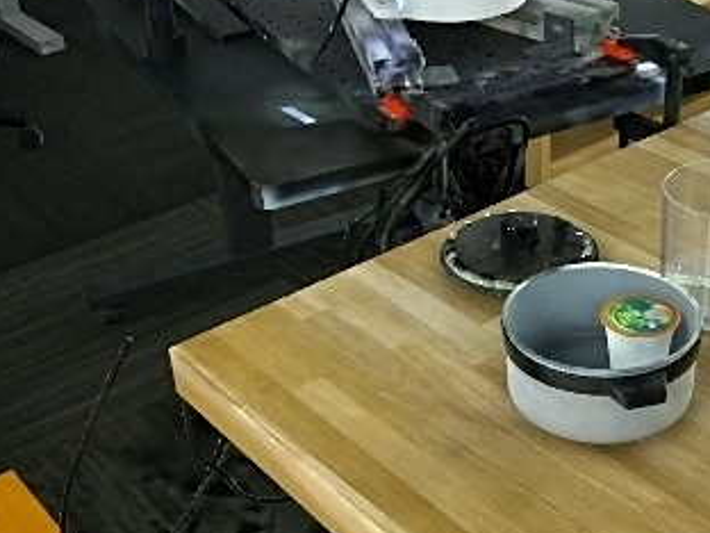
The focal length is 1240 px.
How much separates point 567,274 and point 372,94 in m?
0.427

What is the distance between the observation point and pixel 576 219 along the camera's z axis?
3.300 feet

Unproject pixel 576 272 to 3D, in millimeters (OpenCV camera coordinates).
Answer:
(150, 4, 831)

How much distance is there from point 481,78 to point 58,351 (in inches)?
49.58

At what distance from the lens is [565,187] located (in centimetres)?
105.5

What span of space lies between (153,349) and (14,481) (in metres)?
0.374

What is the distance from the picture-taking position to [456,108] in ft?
3.834

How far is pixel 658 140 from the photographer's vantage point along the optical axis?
1120 millimetres

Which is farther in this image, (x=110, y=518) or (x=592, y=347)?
(x=110, y=518)

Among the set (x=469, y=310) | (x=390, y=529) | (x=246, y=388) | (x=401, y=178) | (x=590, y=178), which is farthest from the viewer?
(x=401, y=178)

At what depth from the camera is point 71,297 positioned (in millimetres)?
2397

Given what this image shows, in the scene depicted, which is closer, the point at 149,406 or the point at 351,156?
the point at 351,156

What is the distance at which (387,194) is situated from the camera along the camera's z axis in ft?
3.748

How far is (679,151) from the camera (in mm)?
1097

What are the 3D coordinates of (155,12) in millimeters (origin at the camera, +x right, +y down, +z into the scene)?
(-210, -268, 1323)

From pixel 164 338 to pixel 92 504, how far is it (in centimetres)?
43.7

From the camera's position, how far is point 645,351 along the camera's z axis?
0.786 metres
